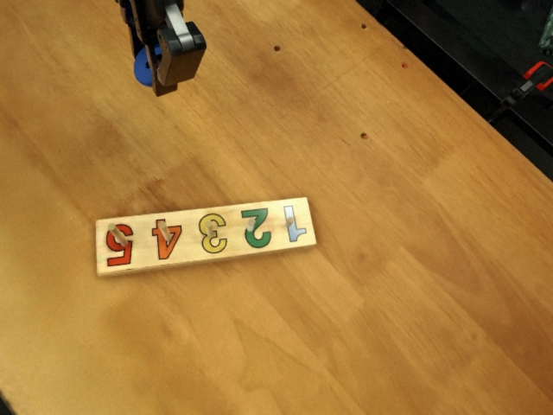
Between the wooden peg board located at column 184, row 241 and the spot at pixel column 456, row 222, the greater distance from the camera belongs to the spot at pixel column 456, row 222.
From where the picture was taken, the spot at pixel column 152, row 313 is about 37 centimetres away.
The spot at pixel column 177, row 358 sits 36 centimetres from the camera.
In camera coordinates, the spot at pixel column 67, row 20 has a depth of 47 centimetres.
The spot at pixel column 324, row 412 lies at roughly 37 centimetres from the camera.
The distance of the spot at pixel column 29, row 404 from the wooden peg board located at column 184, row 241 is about 19 centimetres.
